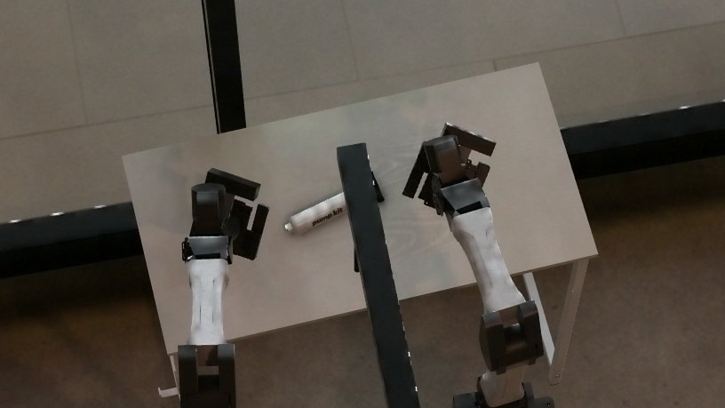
**Question:** how far is it the spot at pixel column 281, row 189 to the spot at pixel column 436, row 247
Measure in cm. Round it.
**Answer:** roughly 31 centimeters

**Question:** which is nearer, the spot at pixel column 392, row 292 or the spot at pixel column 436, row 247
**Answer:** the spot at pixel column 392, row 292

**Question:** Please report the distance between the lens and the spot at pixel column 572, row 248. Measure in cm. Round it.
**Answer:** roughly 450 centimeters

**Question:** Measure how far the spot at pixel column 528, row 290 and the spot at pixel column 392, row 292 are from each other. Measure in cm. Round it.
**Answer:** roughly 197 centimeters

**Question:** What's the distance from my viewpoint to the spot at pixel column 281, row 189 (cm)? Round it.
**Answer:** roughly 455 centimeters

**Question:** In this image, is the spot at pixel column 515, row 204 over 1000 centimeters away from the camera? Write 1 for yes and 0 for no.
**Answer:** 0

**Question:** Check whether the distance from the camera to the spot at pixel column 528, row 290 exceeds 250 centimeters. Write 1 for yes and 0 for no.
**Answer:** 1

**Question:** need distance the spot at pixel column 515, row 204 to the spot at pixel column 579, row 285
Measure in cm. Round it.
**Answer:** roughly 23 centimeters

